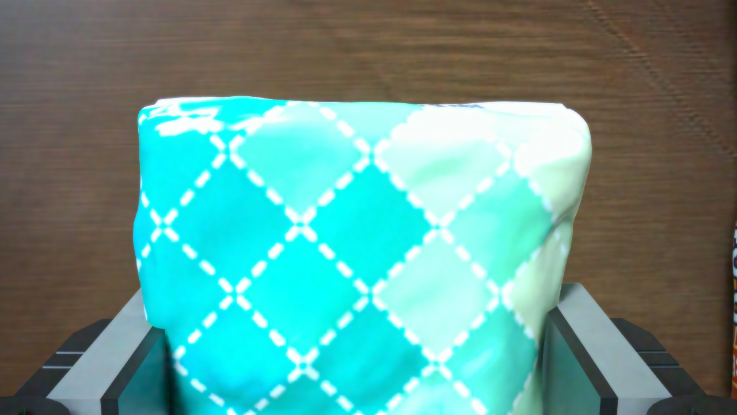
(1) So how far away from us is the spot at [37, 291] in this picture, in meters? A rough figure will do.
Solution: 0.18
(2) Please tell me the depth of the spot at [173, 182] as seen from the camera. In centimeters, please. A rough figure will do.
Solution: 9
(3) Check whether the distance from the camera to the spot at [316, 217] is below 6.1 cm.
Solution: No
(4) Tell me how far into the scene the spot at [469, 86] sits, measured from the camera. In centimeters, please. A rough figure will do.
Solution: 18
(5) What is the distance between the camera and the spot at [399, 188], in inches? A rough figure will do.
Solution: 4
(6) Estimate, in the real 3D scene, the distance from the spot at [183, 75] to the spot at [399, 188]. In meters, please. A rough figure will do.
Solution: 0.10
